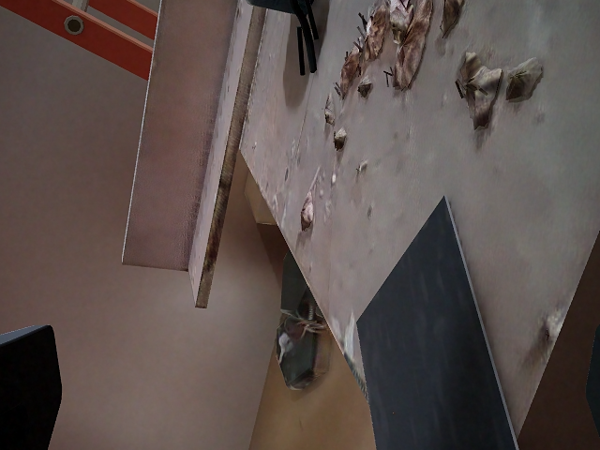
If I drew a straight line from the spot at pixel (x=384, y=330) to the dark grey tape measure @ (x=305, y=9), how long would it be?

266 millimetres.

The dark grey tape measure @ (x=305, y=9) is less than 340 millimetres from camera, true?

No.

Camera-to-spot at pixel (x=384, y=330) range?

304 millimetres.

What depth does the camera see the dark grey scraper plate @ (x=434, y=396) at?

257 millimetres.

